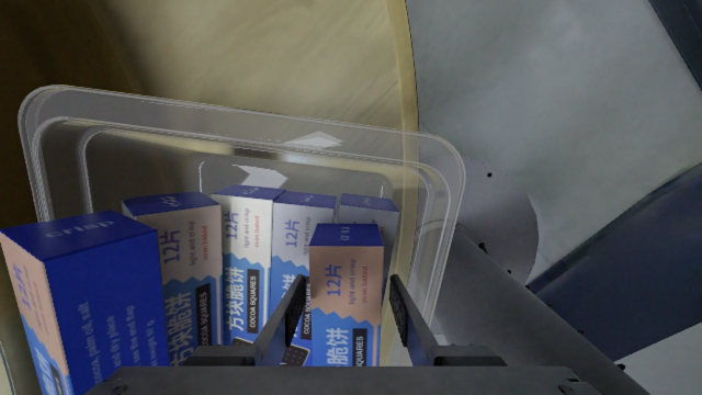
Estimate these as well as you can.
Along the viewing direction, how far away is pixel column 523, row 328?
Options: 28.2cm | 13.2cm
28.2cm
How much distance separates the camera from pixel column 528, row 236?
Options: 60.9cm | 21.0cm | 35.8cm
60.9cm
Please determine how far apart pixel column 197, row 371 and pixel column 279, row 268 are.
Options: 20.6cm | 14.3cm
14.3cm
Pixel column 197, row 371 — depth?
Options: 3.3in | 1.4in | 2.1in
3.3in
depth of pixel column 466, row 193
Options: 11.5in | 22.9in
22.9in
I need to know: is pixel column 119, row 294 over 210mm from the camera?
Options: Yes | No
No
